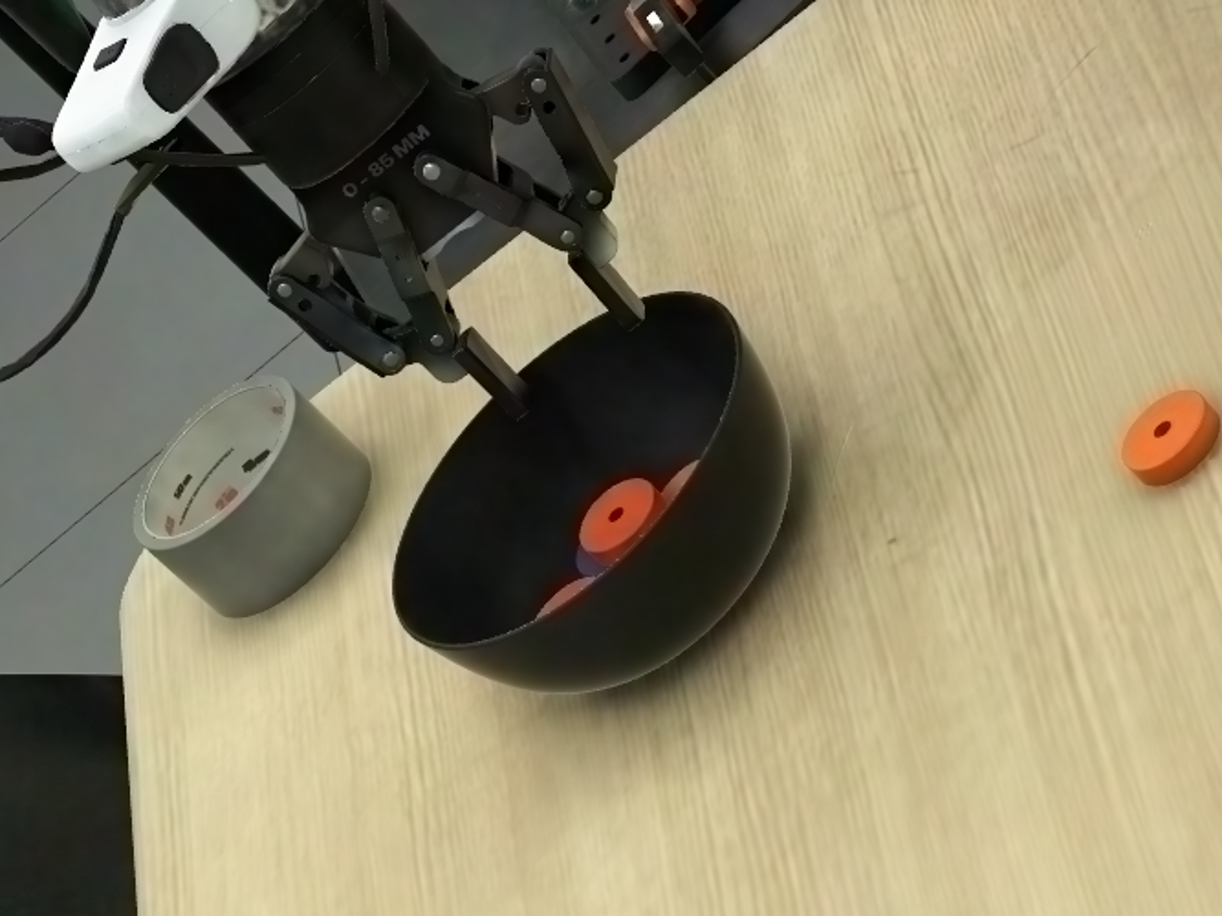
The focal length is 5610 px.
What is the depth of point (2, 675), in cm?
274.0
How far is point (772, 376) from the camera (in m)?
2.197
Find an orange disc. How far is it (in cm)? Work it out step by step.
Location: (1169, 451)
Edge pixels: (1134, 475), (1208, 401)
Size in pixels = sqrt((1208 - 1134)^2 + (475 - 401)^2) = 105 px
Actual size ≈ 3.6 cm
Depth = focal length * actual size / size in pixels = 5610 * 3.6 / 105 = 192.3 cm
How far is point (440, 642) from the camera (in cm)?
213.2
